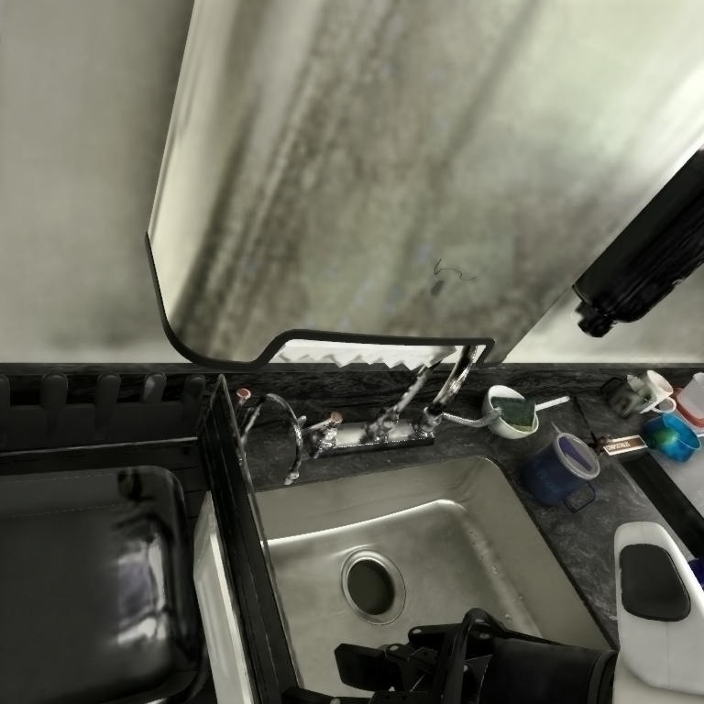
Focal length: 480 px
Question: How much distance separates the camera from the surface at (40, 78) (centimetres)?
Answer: Roughly 33.2 centimeters.

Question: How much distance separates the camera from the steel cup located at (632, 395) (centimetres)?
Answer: Roughly 117.7 centimeters.

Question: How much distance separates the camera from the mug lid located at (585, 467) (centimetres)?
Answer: Roughly 82.7 centimeters.

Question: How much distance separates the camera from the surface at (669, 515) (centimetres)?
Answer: Roughly 122.0 centimeters.

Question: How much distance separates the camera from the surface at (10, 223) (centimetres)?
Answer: Roughly 39.7 centimeters.

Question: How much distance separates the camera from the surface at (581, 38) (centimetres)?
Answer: Roughly 23.2 centimeters.

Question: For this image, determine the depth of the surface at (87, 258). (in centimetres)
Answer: It's 44.6 centimeters away.

